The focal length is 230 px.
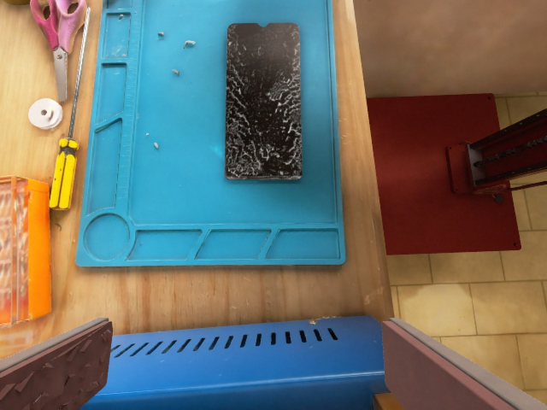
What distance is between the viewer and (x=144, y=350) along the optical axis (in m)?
0.160

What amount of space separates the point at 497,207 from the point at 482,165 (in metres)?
0.163

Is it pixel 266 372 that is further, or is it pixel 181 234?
pixel 181 234

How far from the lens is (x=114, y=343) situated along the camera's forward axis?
17.6 cm

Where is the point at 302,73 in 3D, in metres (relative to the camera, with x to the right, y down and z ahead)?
(0.030, -0.132, 0.233)

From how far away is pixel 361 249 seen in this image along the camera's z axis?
0.697 feet

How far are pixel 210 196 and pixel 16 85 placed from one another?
234 millimetres

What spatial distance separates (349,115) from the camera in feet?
0.754

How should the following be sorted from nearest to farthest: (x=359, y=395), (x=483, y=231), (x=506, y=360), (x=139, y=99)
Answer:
(x=359, y=395)
(x=139, y=99)
(x=483, y=231)
(x=506, y=360)

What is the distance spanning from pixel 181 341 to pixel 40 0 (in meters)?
0.366

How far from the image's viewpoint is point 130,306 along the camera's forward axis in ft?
0.681

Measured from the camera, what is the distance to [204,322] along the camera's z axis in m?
0.205

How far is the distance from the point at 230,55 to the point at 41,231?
0.239m

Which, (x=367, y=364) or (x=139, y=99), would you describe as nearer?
(x=367, y=364)

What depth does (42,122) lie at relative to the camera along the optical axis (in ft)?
0.742

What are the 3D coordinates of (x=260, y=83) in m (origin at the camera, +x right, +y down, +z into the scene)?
(-0.013, -0.119, 0.228)

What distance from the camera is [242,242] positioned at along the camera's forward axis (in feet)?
0.693
